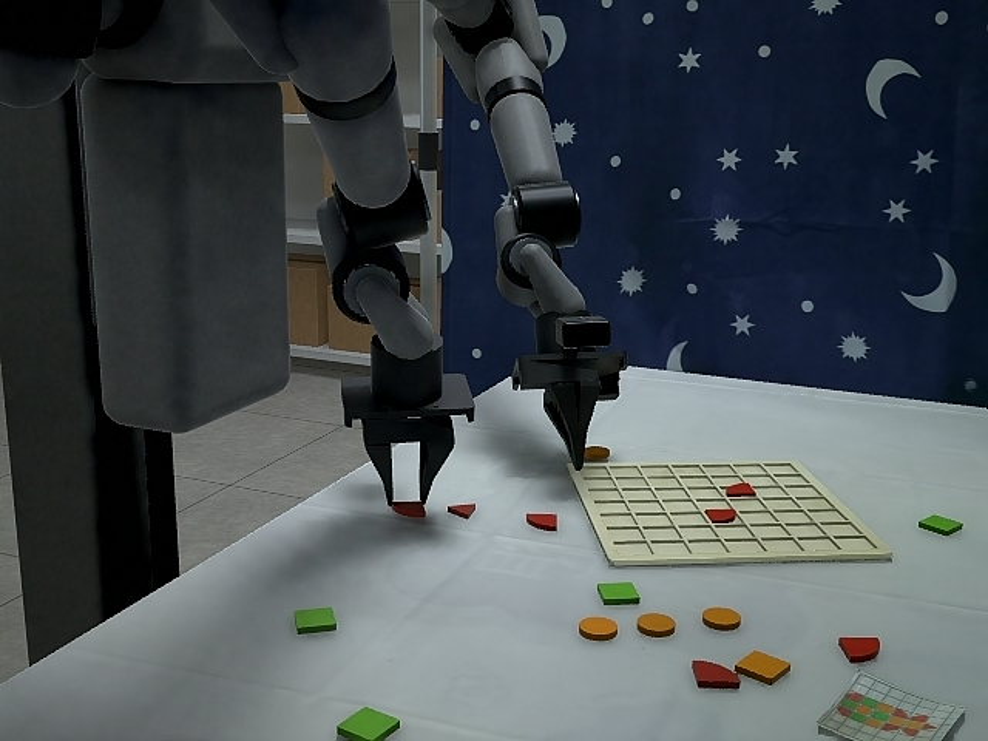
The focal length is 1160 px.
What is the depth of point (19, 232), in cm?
99.2
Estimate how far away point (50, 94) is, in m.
0.813
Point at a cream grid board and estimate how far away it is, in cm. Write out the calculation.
Pixel: (797, 527)
Opposite edges: (586, 514), (848, 510)
Size in pixels = sqrt((848 - 586)**2 + (514 - 510)**2) = 262 px
Real size ~ 22.2 cm
Distance = focal length * real size / size in pixels = 1160 * 22.2 / 262 = 98.3 cm
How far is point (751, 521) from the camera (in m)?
0.957
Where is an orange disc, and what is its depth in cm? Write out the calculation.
Pixel: (661, 625)
Opposite edges: (636, 625), (675, 625)
Size in pixels = 675 - 636 = 39 px
Real size ~ 2.6 cm
Distance = focal length * real size / size in pixels = 1160 * 2.6 / 39 = 77.3 cm
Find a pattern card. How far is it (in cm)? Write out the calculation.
Pixel: (888, 718)
Opposite edges: (838, 698), (944, 736)
Size in pixels = sqrt((944 - 838)**2 + (736 - 698)**2) = 113 px
Real size ~ 6.4 cm
Distance = focal length * real size / size in pixels = 1160 * 6.4 / 113 = 65.7 cm
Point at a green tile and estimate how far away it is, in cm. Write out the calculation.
Pixel: (610, 596)
Opposite edges: (598, 593), (637, 593)
Size in pixels = 637 - 598 = 39 px
Real size ~ 2.7 cm
Distance = focal length * real size / size in pixels = 1160 * 2.7 / 39 = 80.3 cm
